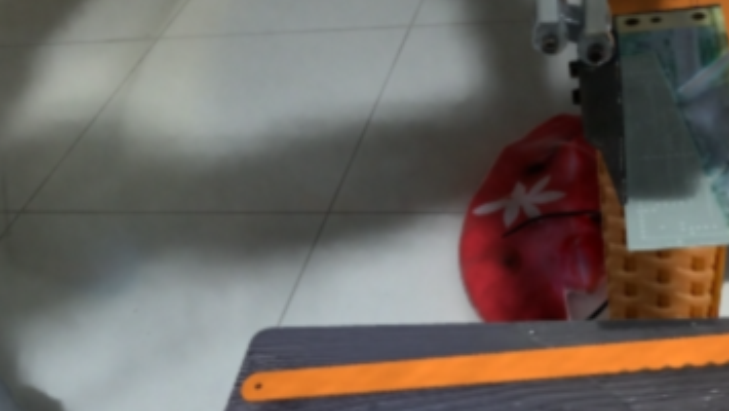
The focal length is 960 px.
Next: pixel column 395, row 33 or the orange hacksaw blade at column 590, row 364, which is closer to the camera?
the orange hacksaw blade at column 590, row 364
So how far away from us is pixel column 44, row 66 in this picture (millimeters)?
about 1590 millimetres
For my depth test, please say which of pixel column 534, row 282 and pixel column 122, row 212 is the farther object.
pixel column 122, row 212
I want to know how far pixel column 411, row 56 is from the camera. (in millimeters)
about 1372 millimetres
